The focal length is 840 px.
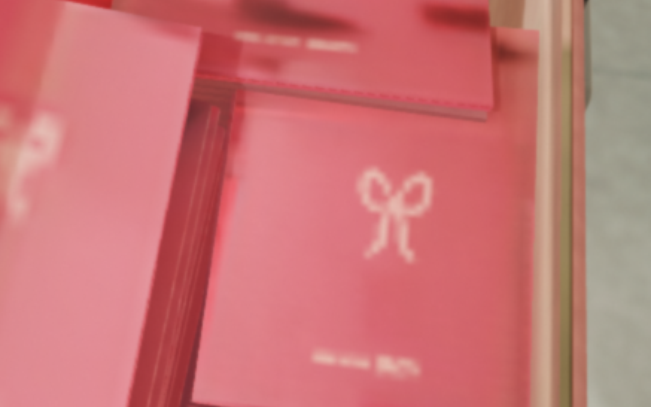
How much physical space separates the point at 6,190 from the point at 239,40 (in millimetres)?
105

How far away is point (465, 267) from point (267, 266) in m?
0.066

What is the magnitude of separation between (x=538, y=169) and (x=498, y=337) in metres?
0.063

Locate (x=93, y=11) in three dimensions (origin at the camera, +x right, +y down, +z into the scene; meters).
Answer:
(-0.083, -0.069, 0.298)

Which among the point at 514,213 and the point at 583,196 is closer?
the point at 583,196

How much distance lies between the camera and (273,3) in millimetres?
328

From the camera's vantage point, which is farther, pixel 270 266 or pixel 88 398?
pixel 270 266

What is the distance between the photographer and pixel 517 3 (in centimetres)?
39.9

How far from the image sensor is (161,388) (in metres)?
0.257

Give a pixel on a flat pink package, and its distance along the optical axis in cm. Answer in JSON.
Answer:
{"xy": [45, 236], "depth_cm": 25.8}

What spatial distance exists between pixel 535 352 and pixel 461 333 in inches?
0.93

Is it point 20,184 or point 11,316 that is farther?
point 20,184

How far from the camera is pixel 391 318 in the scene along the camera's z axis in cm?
27.4

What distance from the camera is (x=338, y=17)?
32.6cm

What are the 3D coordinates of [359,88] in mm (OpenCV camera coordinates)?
(12, -42, 309)

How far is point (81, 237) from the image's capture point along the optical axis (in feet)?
0.845

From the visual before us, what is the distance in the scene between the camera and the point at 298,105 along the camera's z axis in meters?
0.315

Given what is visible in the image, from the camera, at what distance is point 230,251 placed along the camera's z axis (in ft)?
0.936
